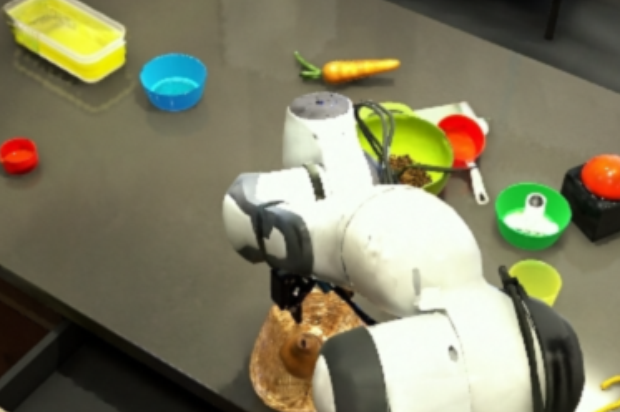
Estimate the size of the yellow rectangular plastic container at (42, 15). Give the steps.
Physical size: about 25.4 cm
Opposite edges: (10, 1), (124, 64)
Size in the image = sqrt((124 - 10)^2 + (64 - 1)^2) = 130 px
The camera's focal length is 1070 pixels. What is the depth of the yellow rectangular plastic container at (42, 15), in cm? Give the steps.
Depth = focal length * physical size / size in the image = 1070 * 25.4 / 130 = 209.1 cm
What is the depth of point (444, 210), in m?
0.889
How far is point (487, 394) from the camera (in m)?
0.811
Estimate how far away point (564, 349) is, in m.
0.828
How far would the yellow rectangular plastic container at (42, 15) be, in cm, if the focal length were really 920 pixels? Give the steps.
Depth = focal length * physical size / size in the image = 920 * 25.4 / 130 = 179.8 cm
